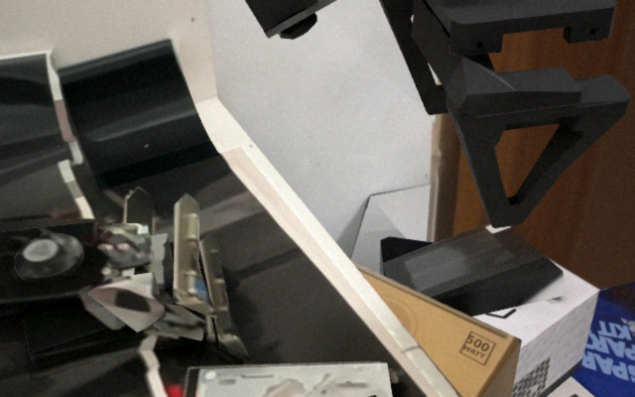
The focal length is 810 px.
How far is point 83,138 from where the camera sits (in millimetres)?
743

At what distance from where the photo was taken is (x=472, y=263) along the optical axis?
38.34 inches

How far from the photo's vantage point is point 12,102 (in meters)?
0.718

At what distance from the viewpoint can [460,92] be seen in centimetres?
29.8

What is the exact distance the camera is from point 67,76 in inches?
29.22

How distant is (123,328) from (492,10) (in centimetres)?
35.5

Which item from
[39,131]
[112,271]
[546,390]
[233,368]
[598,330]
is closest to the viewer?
[233,368]

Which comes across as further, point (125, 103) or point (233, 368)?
point (125, 103)

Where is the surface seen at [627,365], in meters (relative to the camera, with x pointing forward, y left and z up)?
(1.164, -0.446, -0.240)

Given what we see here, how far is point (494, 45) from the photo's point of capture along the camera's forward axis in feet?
0.987

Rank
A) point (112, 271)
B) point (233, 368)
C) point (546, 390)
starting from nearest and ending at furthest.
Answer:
point (233, 368) < point (112, 271) < point (546, 390)

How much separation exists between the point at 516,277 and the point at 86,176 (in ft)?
1.604

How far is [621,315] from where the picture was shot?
124.2 cm

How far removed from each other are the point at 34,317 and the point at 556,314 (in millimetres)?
611

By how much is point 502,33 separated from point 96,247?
38.5 centimetres

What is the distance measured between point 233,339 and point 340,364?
0.244ft

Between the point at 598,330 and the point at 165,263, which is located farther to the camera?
the point at 598,330

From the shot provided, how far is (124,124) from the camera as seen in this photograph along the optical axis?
2.484 ft

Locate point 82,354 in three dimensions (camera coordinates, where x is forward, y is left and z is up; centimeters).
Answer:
(55.9, 16.2, -10.8)

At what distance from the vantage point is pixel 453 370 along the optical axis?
726 mm

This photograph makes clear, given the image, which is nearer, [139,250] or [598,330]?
[139,250]

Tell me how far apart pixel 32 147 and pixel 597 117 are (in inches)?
21.70

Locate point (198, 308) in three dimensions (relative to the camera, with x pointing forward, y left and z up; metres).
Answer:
(0.528, 0.077, -0.072)
